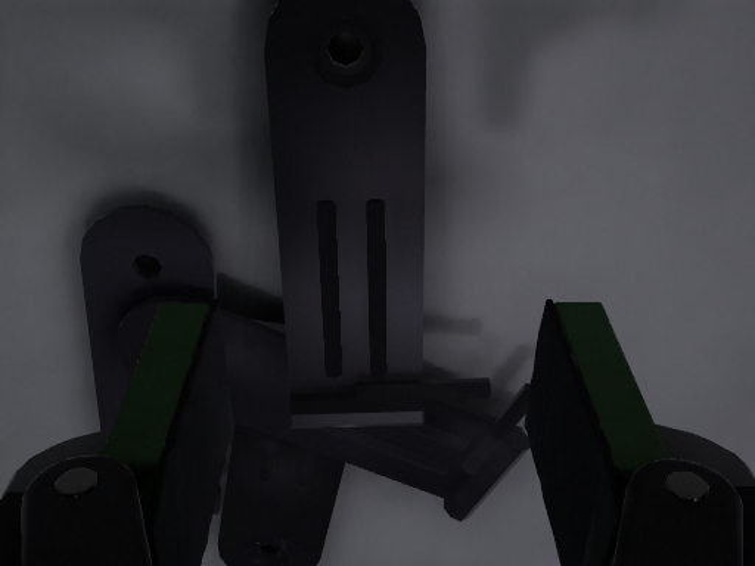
fingertip centering move for the point at <655, 93>: 2.1 inches right; 1.1 inches up
remaining TCP advance to the point at <655, 93>: 2.0 inches
TCP lateral offset to the point at <279, 310>: 0.9 inches left
jaw tip to the point at <623, 297> distance: 3.2 inches
end effector approach distance the point at <279, 310>: 2.5 inches
